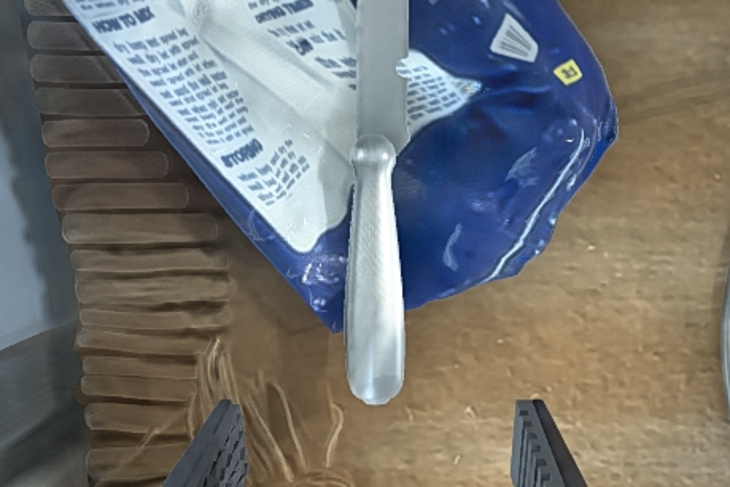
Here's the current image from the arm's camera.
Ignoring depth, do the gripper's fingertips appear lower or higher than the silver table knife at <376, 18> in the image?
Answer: lower
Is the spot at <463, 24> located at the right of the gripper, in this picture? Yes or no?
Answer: yes
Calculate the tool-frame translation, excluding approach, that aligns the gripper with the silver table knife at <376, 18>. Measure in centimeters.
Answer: left 0.5 cm / up 11.3 cm
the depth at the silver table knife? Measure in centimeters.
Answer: 17.7 cm
